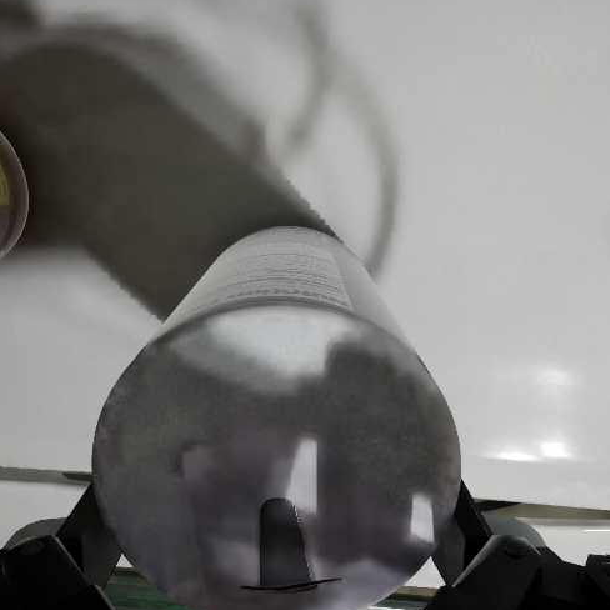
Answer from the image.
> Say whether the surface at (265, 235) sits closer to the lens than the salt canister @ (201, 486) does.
No.
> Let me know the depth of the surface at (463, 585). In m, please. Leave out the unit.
0.103
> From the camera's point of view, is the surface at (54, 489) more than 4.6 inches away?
Yes.
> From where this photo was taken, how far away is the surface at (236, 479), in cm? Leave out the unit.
12.3
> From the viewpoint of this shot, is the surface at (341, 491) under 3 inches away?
No.
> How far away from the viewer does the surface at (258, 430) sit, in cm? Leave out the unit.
12.0
